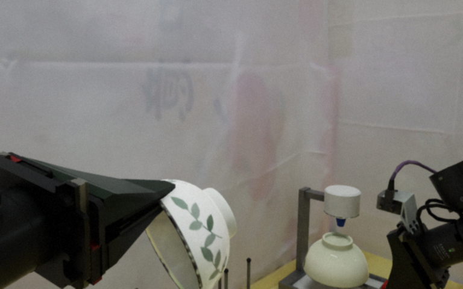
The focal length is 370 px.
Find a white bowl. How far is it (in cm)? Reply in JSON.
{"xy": [344, 267], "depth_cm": 61.8}
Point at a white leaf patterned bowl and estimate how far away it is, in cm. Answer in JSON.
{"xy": [190, 221], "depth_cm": 29.1}
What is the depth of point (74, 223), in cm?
23.1
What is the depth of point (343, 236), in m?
0.673
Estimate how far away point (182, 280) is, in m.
0.360
